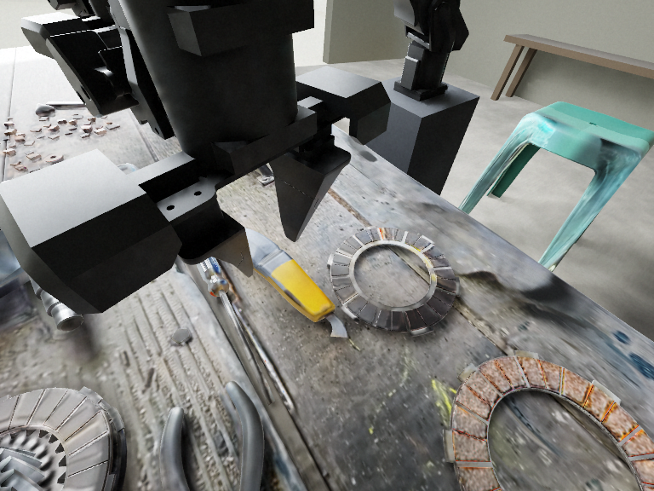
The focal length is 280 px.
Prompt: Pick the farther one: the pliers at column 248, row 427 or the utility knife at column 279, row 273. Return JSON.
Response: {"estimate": "utility knife"}

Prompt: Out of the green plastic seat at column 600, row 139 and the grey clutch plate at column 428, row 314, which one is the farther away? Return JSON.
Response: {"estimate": "green plastic seat"}

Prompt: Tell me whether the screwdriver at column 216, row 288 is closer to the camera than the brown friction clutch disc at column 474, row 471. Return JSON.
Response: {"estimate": false}

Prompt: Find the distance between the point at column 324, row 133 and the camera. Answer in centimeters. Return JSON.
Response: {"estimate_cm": 16.8}

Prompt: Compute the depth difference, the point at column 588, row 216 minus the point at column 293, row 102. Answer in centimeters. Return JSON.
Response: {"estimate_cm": 69.7}

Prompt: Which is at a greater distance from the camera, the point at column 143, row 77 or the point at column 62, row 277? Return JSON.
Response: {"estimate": "point at column 143, row 77"}

